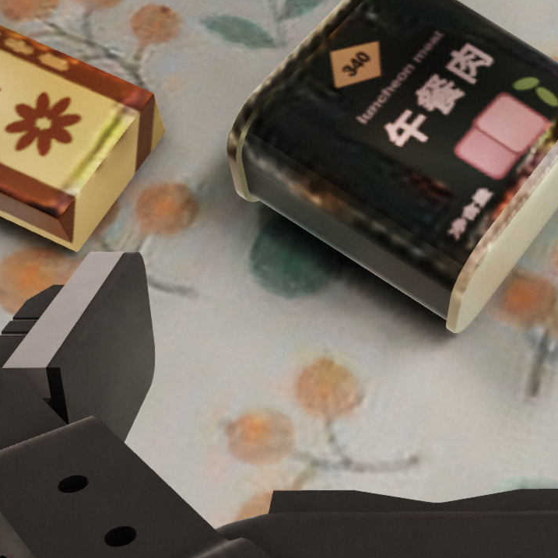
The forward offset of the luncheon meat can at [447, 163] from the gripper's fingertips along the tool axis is 5.9 inches.
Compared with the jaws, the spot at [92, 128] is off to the left.
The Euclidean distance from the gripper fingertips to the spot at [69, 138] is 8.6 inches.
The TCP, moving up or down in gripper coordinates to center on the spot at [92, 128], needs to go 1.1 inches down.
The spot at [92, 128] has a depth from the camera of 13.4 inches.
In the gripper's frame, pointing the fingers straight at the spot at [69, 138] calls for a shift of 4.7 inches to the left and 1.2 inches down.
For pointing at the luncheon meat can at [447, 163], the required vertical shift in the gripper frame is down.
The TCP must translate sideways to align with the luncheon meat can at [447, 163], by 0.3 inches to the right.
